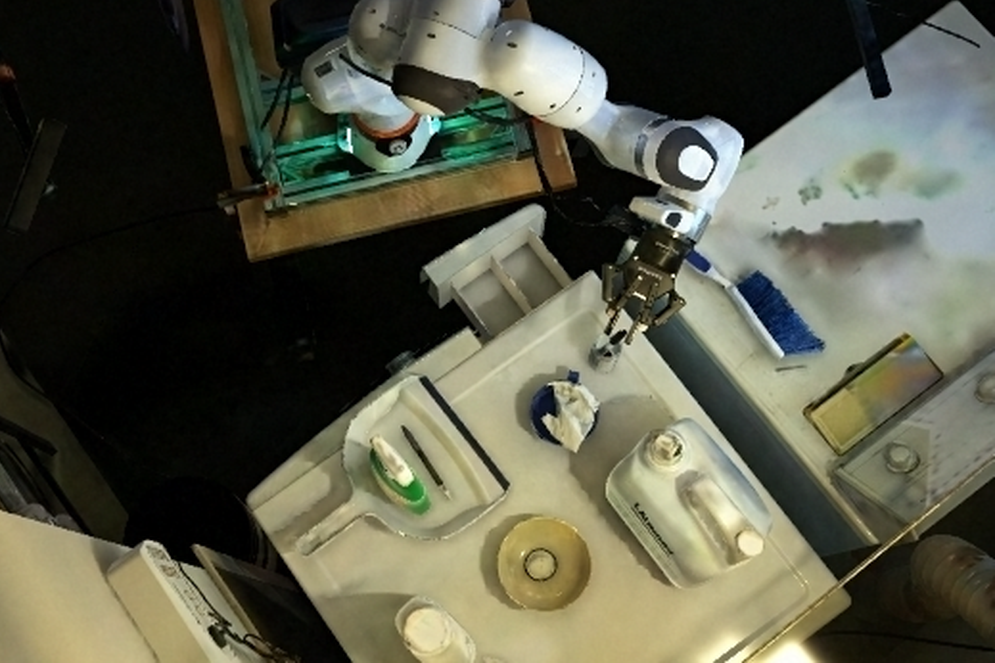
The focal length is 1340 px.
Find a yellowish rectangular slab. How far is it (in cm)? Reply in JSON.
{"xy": [903, 380], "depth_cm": 219.0}
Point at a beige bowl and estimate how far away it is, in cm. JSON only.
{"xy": [509, 556], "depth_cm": 207.8}
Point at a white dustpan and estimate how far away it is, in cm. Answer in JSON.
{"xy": [482, 478], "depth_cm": 211.6}
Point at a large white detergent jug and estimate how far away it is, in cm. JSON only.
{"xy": [671, 495], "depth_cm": 191.5}
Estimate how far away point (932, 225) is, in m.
2.27
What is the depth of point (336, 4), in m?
2.35
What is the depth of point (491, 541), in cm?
210.4
